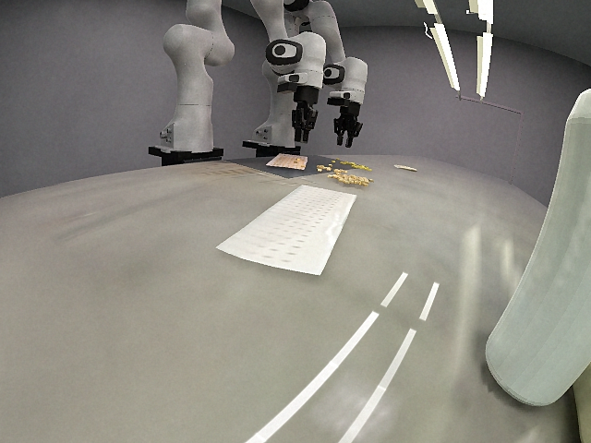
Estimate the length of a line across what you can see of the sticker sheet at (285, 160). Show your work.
Real size ≈ 10.4 cm
Opposite edges: (272, 159), (306, 163)
Size in the image = √((306 − 272)² + (163 − 159)²) = 34 px
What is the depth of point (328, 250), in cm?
24.4
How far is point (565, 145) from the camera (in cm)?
7.8
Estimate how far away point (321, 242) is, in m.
0.260
